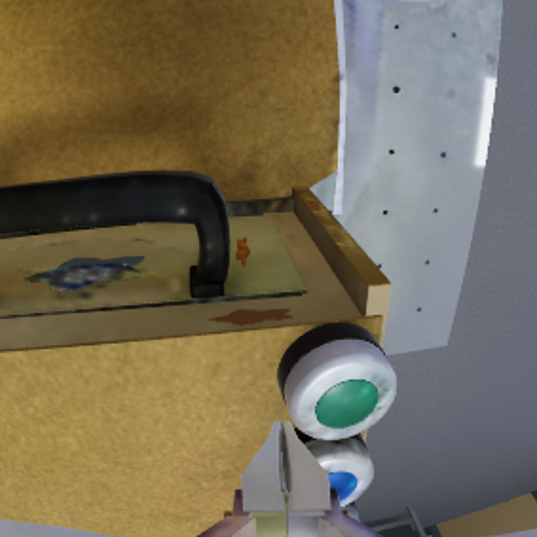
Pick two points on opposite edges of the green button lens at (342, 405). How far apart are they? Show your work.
True size ≈ 3.8 cm
Edge pixels: (320, 421), (373, 385)
Size in the image = √((373 - 320)² + (421 - 385)²) = 64 px
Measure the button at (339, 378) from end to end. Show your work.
True size ≈ 6.6 cm
Edge pixels: (286, 405), (386, 355)
Size in the image = √((386 - 286)² + (405 - 355)²) = 112 px
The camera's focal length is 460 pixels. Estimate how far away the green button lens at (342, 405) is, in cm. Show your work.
Distance = focal length · true size / size in the image = 460 · 3.8 / 64 = 27.3 cm
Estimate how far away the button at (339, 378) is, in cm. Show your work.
Distance = focal length · true size / size in the image = 460 · 6.6 / 112 = 27.1 cm
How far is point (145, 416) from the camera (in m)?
0.287
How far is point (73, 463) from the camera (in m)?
0.297
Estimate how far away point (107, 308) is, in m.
0.298
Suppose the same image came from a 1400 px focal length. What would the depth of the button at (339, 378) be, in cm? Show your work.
Distance = focal length · true size / size in the image = 1400 · 6.6 / 112 = 82.5 cm
